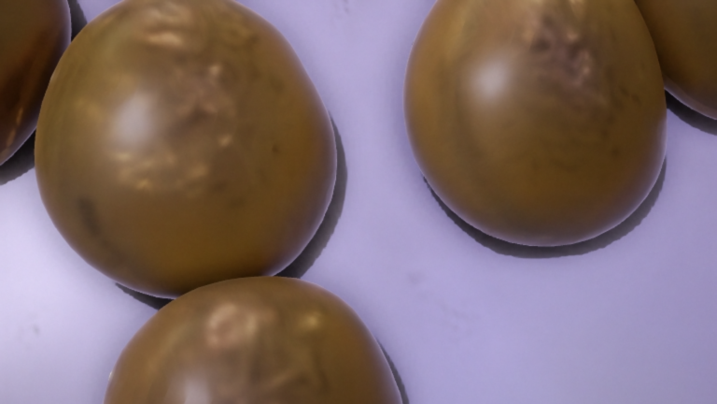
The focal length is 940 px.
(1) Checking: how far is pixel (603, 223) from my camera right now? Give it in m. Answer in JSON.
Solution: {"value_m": 0.211}
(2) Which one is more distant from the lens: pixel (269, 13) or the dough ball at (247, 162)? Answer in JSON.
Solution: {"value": "pixel (269, 13)"}
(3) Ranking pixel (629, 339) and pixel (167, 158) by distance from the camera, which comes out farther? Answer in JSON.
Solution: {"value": "pixel (629, 339)"}
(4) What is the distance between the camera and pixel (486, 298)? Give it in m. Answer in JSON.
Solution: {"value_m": 0.218}
